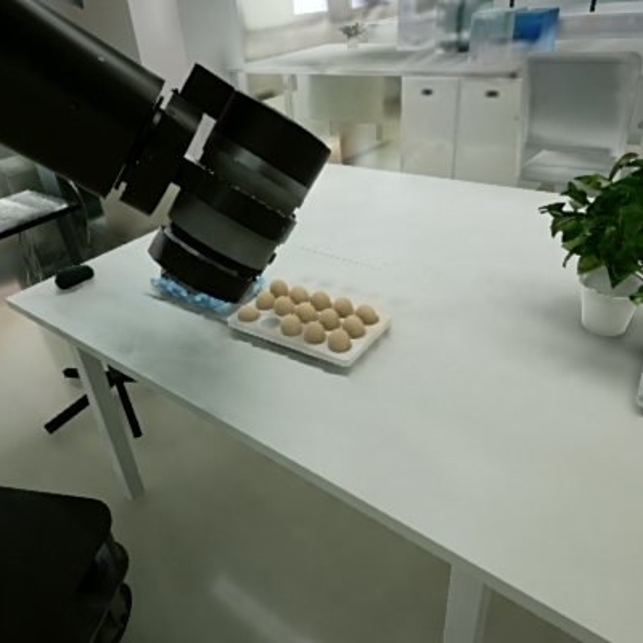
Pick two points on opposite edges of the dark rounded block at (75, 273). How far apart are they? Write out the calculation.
Real size ≈ 9.4 cm
Endpoints: (54, 283), (91, 267)
Size in the image = √((91 - 54)² + (283 - 267)²) = 40 px
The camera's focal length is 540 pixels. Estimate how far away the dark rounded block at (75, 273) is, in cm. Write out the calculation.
Depth = focal length · real size / size in the image = 540 · 9.4 / 40 = 126.9 cm
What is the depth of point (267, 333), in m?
1.019
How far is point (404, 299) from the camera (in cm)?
113.5
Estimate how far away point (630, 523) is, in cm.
64.8
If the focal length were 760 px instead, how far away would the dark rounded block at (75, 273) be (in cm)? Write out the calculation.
Depth = focal length · real size / size in the image = 760 · 9.4 / 40 = 178.6 cm
